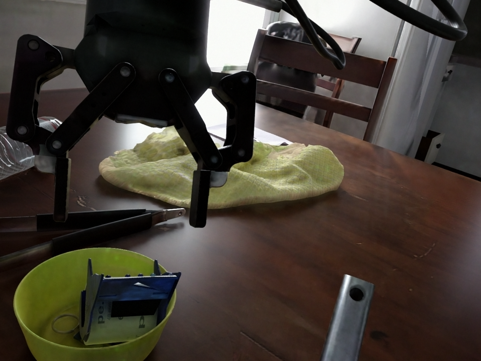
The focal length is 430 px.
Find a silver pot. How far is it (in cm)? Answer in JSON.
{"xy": [350, 332], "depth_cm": 26.9}
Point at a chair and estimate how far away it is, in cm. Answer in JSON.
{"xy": [371, 75], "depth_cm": 121.3}
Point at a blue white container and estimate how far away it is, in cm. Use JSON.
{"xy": [103, 306], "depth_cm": 31.9}
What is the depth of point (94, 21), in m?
0.246
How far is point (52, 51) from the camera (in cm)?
24.1
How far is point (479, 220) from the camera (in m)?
0.732
